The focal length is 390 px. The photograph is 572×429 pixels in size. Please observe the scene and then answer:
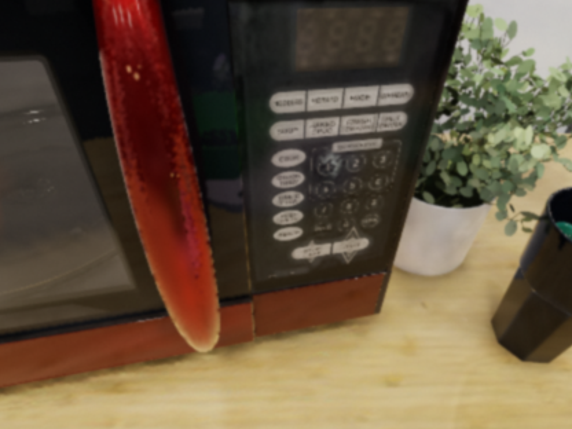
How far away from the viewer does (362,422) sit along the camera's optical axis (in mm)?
271

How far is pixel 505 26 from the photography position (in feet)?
0.81

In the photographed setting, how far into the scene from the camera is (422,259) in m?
0.35

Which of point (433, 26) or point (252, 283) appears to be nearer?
point (433, 26)

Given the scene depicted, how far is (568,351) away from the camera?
0.31 m

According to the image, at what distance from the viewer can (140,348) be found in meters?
0.27

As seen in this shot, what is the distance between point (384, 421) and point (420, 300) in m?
0.11

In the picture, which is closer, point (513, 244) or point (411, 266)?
point (411, 266)

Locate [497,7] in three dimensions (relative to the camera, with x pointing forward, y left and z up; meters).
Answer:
(0.502, -0.279, 0.272)

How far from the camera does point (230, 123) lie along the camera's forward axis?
0.17m

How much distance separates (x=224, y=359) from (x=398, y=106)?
0.750ft

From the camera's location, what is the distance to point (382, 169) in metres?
0.21

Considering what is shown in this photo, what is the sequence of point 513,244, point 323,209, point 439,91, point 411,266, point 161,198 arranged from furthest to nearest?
point 513,244
point 411,266
point 323,209
point 439,91
point 161,198

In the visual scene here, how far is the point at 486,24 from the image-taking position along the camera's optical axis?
0.25 meters

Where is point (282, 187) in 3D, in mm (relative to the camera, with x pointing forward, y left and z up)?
(205, 1, 14)

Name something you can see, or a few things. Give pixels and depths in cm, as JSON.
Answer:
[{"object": "green plant", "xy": [448, 235], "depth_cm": 32.4}]

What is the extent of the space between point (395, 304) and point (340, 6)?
0.861 ft

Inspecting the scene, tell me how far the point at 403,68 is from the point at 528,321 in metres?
0.22
